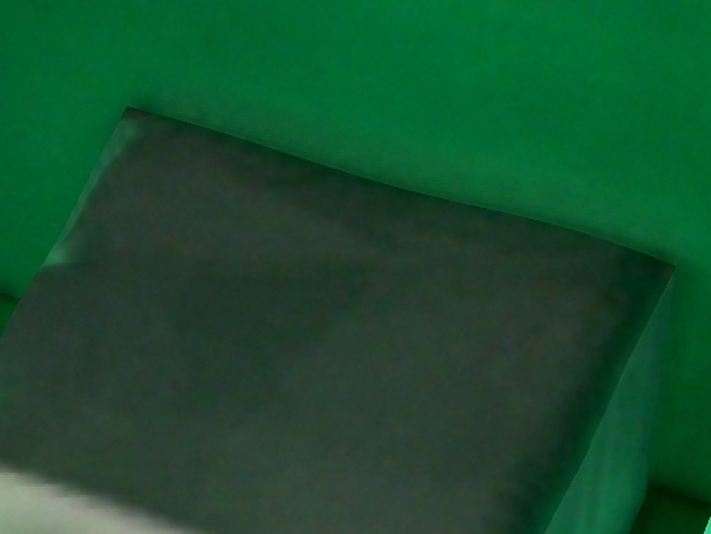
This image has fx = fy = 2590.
From the viewpoint of this photo, the surface at [623, 174] is 886 mm away.
Out of the surface at [74, 485] and the surface at [52, 13], closest to the camera is the surface at [74, 485].
From the look of it, the surface at [152, 84] is 941 mm from the camera.
From the lens, the surface at [78, 205] is about 893 mm away.
Along the camera's viewing axis, the surface at [463, 258] is 863 mm out.
The estimated distance from the surface at [28, 48] to the surface at [52, 13] is 20 mm.
From the surface at [78, 205] to the surface at [623, 174] it is 188 mm.
